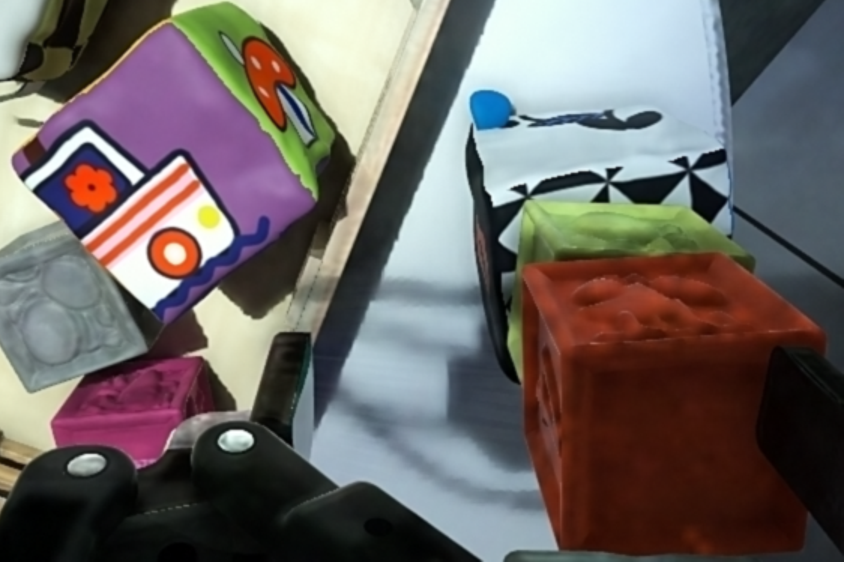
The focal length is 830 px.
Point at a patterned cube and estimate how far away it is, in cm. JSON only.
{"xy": [636, 169], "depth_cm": 26.9}
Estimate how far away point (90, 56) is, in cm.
33.9
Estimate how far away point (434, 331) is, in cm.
37.8
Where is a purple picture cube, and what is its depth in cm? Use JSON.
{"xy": [108, 161], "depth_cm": 27.1}
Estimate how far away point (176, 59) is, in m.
0.258
